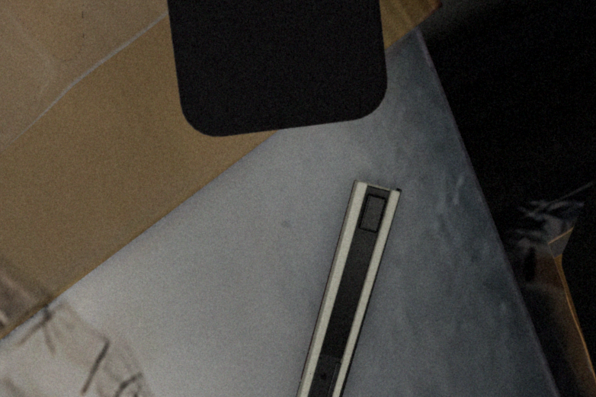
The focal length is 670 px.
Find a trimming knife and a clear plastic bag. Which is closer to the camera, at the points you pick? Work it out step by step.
Trimming knife: at (350, 272), depth ≈ 29.1 cm
Clear plastic bag: at (16, 38), depth ≈ 26.3 cm
Compare the depths: 26.3 < 29.1
Answer: clear plastic bag
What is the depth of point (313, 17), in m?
0.14
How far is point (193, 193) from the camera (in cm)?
29.2
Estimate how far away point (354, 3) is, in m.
0.14
